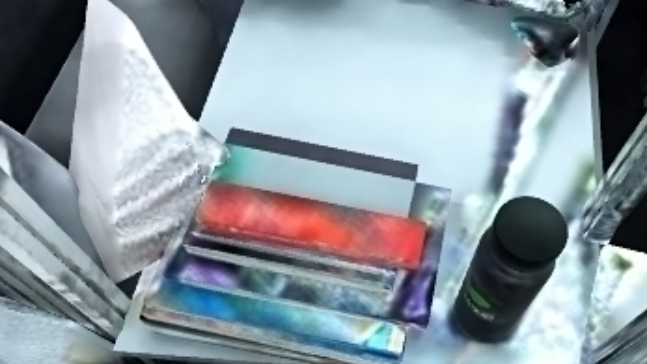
the black bottle at (487, 314) camera depth = 0.57 m
the book at (187, 269) depth estimate = 0.60 m
how much farther point (235, 167) is than point (530, 200) = 0.13 m
less depth (point (185, 77) vs point (319, 327)) = point (319, 327)
dist point (235, 167) to the book at (187, 269) = 0.12 m
point (213, 73) z distance from camera = 1.01 m
